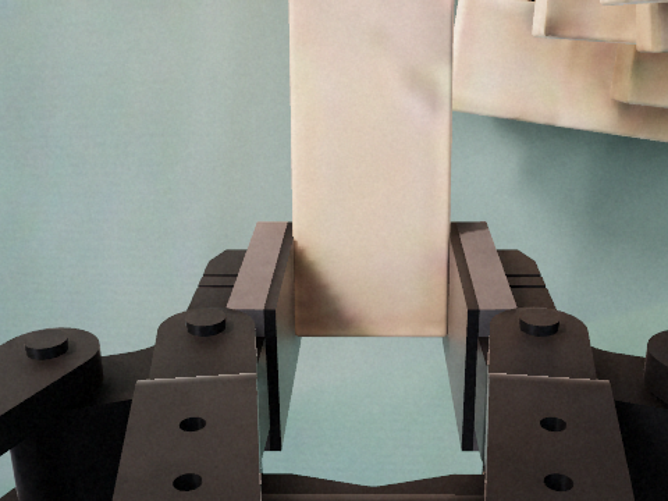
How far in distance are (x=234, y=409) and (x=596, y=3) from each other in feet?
0.366

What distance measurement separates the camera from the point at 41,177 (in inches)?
9.41

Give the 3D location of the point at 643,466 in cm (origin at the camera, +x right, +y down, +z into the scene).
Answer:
(3.7, 2.6, 11.1)

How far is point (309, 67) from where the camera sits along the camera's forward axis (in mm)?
143

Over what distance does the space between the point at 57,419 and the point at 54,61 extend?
14.4 cm

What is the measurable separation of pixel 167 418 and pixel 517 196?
161mm

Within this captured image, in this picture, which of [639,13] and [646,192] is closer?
[639,13]

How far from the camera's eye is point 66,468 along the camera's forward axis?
0.368 ft

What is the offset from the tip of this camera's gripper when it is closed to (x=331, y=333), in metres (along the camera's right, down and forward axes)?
(-0.007, 0.007, -0.004)

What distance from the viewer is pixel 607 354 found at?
120 mm

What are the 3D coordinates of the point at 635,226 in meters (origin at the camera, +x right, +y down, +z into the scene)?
(0.076, -0.006, 0.235)

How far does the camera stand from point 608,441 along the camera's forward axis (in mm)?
84

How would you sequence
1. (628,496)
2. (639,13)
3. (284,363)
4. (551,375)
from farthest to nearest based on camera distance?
(639,13) → (284,363) → (551,375) → (628,496)

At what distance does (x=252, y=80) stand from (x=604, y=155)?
0.089 meters

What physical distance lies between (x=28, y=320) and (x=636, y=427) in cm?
17.9

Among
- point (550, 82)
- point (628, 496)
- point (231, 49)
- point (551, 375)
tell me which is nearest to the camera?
point (628, 496)

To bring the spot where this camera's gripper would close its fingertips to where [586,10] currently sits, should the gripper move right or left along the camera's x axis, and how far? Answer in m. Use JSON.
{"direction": "right", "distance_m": 0.039}

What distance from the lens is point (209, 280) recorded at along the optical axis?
0.144 metres

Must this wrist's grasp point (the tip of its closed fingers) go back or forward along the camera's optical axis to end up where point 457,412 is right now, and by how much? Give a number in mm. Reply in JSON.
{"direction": "back", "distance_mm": 18}

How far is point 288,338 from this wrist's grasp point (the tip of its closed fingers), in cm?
2.0

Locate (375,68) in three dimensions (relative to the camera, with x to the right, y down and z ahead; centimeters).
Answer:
(0.6, -2.7, 14.3)

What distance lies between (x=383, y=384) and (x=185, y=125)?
0.083 m

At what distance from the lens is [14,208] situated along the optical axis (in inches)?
9.49

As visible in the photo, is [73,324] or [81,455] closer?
[81,455]

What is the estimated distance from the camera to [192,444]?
8.5 cm

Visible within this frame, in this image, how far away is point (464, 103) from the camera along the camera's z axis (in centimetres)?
20.0

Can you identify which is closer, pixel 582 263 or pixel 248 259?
pixel 248 259
